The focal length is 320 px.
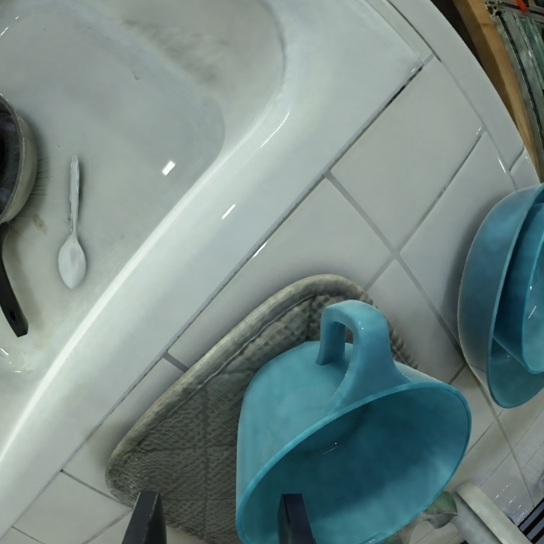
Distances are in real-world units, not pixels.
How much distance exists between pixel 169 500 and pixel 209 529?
0.143 feet

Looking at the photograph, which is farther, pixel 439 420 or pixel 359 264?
pixel 359 264

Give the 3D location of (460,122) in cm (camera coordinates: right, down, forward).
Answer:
(11.6, -8.9, 15.8)

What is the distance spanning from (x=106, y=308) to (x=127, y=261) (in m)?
0.173

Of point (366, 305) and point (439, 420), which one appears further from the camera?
point (439, 420)

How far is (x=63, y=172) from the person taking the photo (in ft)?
0.909

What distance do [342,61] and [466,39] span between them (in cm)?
49.9

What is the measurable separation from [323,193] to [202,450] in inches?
5.58

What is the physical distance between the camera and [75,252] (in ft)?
0.936

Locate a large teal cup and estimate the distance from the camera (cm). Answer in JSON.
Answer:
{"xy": [339, 397], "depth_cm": 8.1}

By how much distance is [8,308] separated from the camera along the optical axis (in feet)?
0.803

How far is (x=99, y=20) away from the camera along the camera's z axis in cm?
23.6

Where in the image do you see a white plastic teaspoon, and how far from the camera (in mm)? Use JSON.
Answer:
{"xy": [73, 255], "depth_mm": 285}

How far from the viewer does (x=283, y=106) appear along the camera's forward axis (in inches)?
5.37

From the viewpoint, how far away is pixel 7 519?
13.2cm

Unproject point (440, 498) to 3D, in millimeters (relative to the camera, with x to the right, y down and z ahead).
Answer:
(163, 202, 217)

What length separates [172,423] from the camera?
0.452 ft

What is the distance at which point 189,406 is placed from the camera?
13.8cm

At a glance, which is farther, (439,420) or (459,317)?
(459,317)
